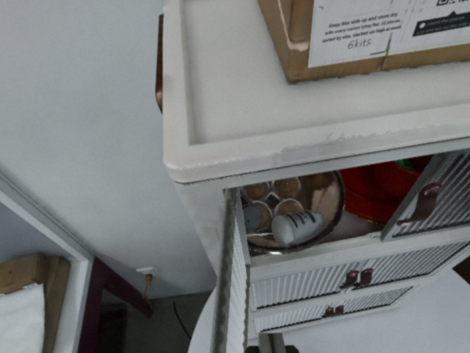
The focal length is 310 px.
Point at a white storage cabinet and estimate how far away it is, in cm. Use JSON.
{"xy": [357, 274], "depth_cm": 52.8}
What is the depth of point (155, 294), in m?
1.525
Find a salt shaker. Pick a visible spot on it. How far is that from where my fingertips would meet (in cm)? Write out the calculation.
Where the fingertips would meet: pixel (271, 350), depth ≈ 15.6 cm
Salt shaker: pixel (301, 227), depth ≈ 40.2 cm
Forward = object depth − fingertip depth = 40.2 − 15.6 = 24.6 cm
Right of the fingertips ≈ 5.1 cm
Down from the fingertips ≈ -1.4 cm
Straight-line distance = √(forward² + right² + down²) = √(24.6² + 5.1² + (-1.4)²) = 25.2 cm
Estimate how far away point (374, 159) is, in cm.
25.6
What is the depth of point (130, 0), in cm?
44.4
